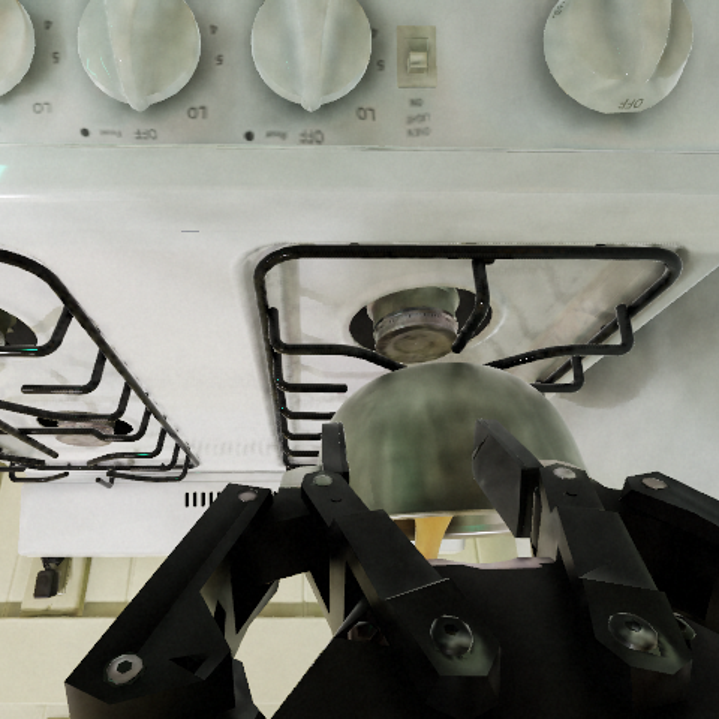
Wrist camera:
Q1. Is the spot at pixel x=709, y=475 higher or lower than the gripper's aim point in the wrist camera, and by what distance?
A1. 8.5 cm down

Q2. Estimate how far the burner grate near x=673, y=259 sits to the left or right of the gripper tips.
A2. 15.1 cm to the right

Q3. Robot, is the knob near x=309, y=42 under 9.4 cm from your finger tips?
A3. no

